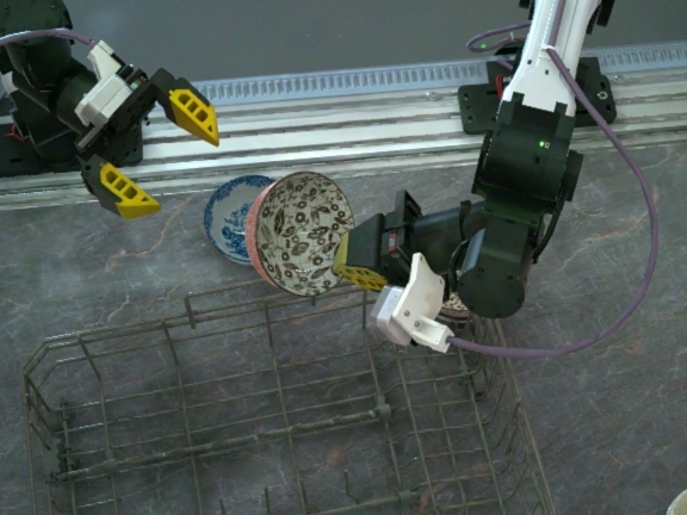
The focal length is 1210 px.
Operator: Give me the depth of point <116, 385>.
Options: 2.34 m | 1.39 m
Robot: 1.39 m
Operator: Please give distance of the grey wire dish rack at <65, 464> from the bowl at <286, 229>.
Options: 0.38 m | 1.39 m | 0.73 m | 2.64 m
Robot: 0.38 m
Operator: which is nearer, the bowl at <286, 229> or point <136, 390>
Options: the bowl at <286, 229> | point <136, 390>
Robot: the bowl at <286, 229>
